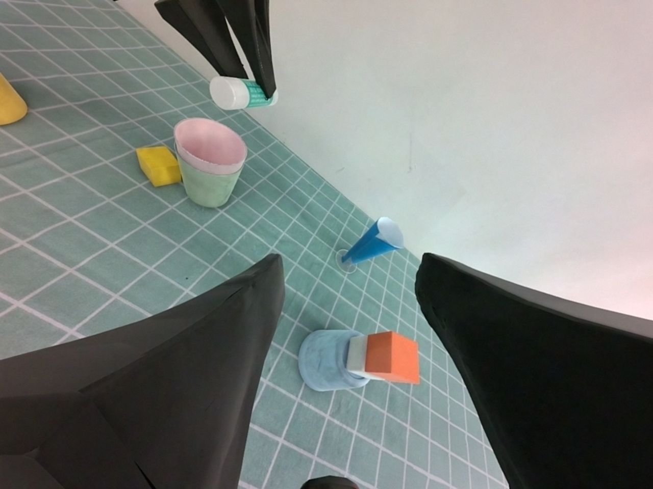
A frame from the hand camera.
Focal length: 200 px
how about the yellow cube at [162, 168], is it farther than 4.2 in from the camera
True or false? true
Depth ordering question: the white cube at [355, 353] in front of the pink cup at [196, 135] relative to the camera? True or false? true
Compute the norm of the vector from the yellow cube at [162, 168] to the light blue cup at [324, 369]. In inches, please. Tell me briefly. approx 12.8 in
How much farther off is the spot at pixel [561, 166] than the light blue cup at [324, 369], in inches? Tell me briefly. Depth difference is 3.3 in.
